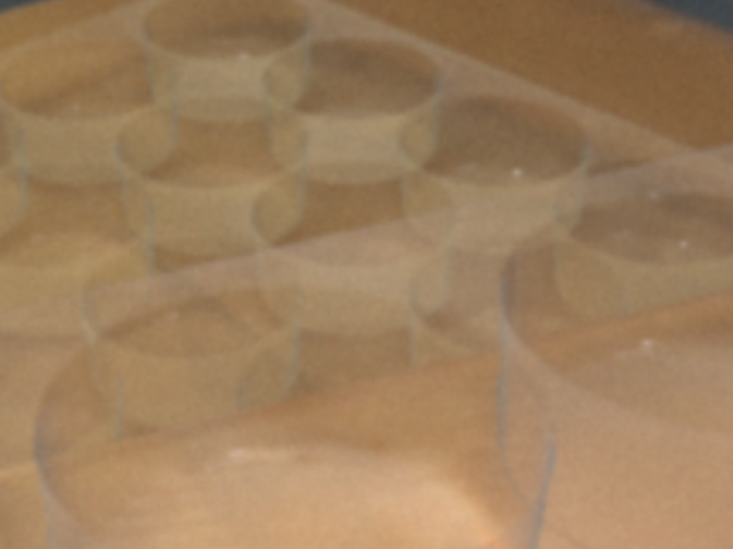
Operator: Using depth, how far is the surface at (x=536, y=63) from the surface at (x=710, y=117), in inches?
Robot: 4.9 inches.
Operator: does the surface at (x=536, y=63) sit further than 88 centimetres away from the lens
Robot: Yep.
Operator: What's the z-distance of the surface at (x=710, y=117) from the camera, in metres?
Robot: 1.085 metres.
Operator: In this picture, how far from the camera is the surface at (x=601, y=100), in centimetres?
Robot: 110.4 centimetres.
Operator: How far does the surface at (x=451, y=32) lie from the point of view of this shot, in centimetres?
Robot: 118.8 centimetres.
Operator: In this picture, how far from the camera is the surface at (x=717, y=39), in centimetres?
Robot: 120.1 centimetres.
